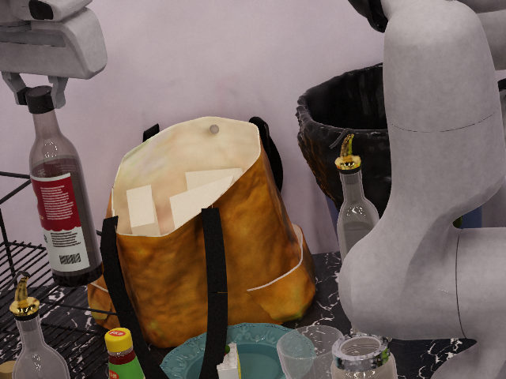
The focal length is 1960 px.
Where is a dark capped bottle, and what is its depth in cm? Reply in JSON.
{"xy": [69, 204], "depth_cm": 234.7}
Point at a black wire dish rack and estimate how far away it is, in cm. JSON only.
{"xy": [13, 264], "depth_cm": 263.8}
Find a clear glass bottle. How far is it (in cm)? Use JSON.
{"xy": [32, 337], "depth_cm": 227.0}
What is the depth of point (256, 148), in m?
2.753
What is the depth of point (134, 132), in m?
2.802
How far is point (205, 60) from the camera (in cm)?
275.3
